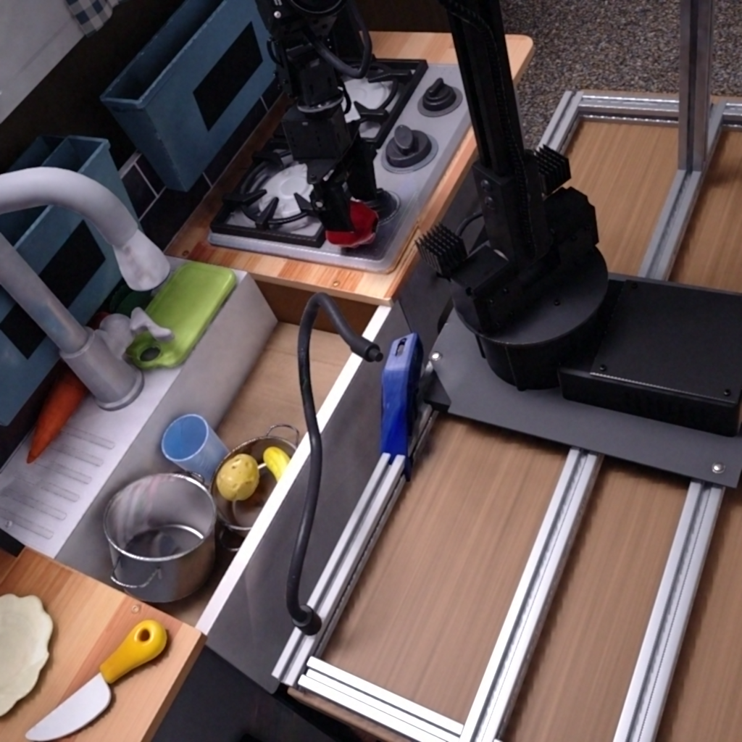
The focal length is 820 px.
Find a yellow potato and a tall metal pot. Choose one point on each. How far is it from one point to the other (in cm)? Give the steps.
Yellow potato: at (233, 474), depth ≈ 72.7 cm
Tall metal pot: at (161, 548), depth ≈ 73.9 cm
Gap in the image plane ≈ 9.6 cm
Depth gap = 73.9 - 72.7 = 1.2 cm
Total distance = sqrt(gap in the image plane^2 + depth gap^2) = sqrt(9.6^2 + 1.2^2) = 9.7 cm
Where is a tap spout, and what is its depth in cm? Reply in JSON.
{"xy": [73, 190], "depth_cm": 55.8}
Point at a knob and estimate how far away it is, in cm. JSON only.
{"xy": [408, 151], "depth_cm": 80.0}
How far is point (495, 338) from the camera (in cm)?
55.2
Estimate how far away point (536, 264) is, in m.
0.58
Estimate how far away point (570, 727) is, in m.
0.49
